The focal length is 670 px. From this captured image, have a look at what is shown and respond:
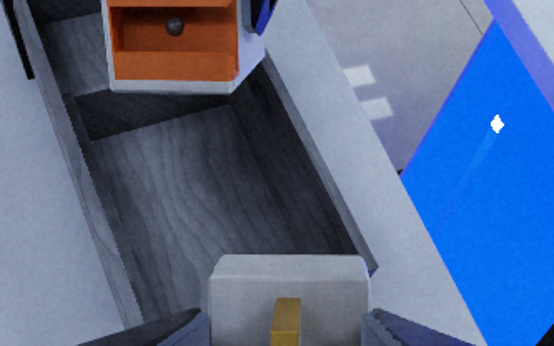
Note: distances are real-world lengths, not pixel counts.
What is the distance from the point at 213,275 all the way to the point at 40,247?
13.0 cm

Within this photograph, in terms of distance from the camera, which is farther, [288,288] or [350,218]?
[350,218]

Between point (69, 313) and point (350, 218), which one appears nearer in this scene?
point (350, 218)

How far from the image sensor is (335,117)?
259 millimetres

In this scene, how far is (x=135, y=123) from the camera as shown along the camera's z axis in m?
0.231

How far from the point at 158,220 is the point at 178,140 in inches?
1.22

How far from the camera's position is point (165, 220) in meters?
0.219

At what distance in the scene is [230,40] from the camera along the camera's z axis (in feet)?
0.462

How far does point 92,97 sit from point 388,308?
0.385 feet

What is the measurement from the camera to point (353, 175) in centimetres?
24.7

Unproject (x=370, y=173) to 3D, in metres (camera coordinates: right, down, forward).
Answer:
(0.035, 0.000, 0.248)

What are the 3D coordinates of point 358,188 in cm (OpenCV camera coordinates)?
(3.0, 0.6, 24.4)

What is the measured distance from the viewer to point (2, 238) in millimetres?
218

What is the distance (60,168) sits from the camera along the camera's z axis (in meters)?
0.233

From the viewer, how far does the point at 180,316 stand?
0.104 metres

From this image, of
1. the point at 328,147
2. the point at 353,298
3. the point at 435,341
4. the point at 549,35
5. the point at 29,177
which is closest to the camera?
the point at 435,341

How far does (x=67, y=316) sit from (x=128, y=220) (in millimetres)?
35
